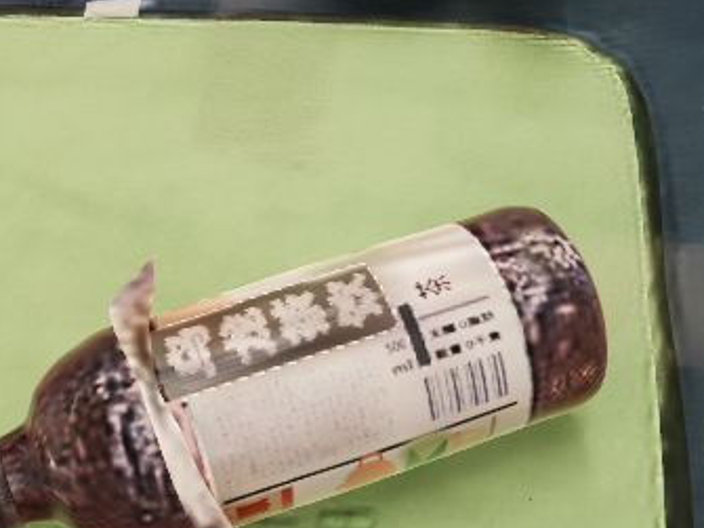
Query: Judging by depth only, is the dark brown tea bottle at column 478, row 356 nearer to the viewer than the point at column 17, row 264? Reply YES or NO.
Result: YES
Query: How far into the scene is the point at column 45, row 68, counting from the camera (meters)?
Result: 0.458m
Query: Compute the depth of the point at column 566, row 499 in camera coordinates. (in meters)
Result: 0.342m
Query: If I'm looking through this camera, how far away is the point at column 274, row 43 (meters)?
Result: 0.469m
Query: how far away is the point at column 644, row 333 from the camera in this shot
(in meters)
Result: 0.381m
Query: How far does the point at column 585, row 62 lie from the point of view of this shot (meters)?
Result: 0.465m
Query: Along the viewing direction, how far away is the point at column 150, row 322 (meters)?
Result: 0.310m
